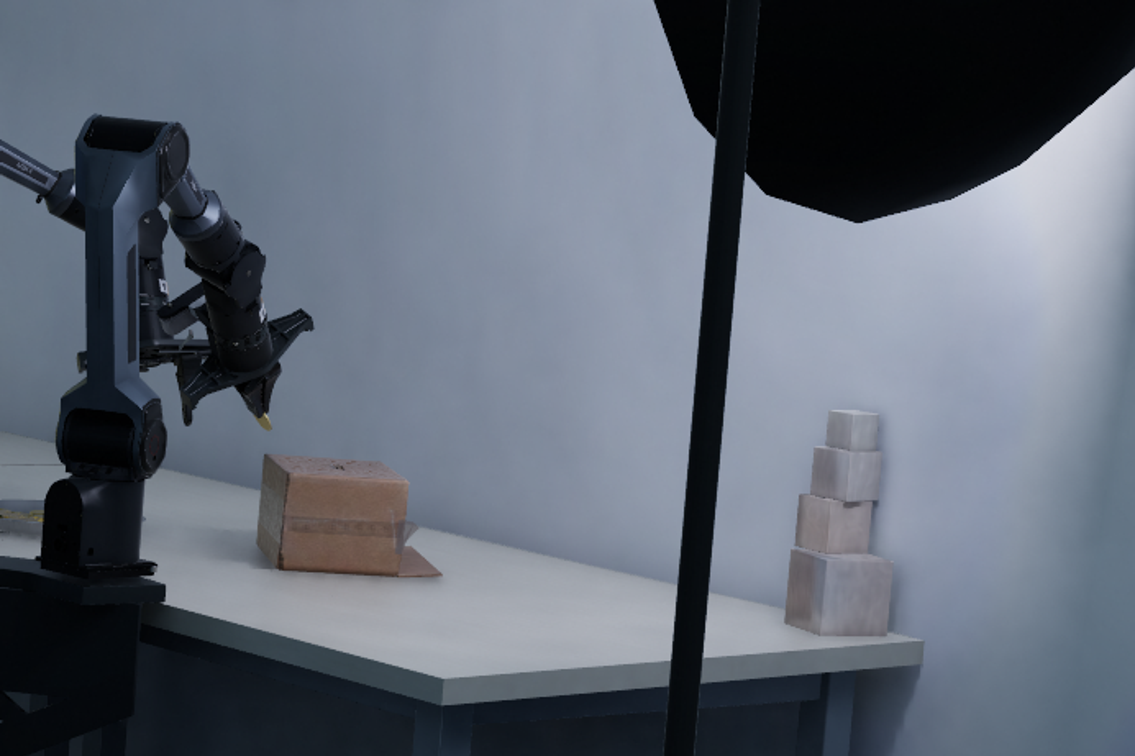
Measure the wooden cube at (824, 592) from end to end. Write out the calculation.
Physical span ≈ 10.9 cm
Edges: (787, 589), (890, 598)
Span in pixels = √((890 − 787)² + (598 − 589)²) = 103 px
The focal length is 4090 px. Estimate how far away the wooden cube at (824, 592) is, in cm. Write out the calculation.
Depth = focal length × physical span / span in pixels = 4090 × 10.9 / 103 = 432.8 cm
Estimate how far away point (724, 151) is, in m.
3.048
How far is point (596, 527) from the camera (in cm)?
458.4
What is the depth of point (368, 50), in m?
4.863
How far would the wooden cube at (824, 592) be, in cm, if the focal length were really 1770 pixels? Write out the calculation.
Depth = focal length × physical span / span in pixels = 1770 × 10.9 / 103 = 187.3 cm
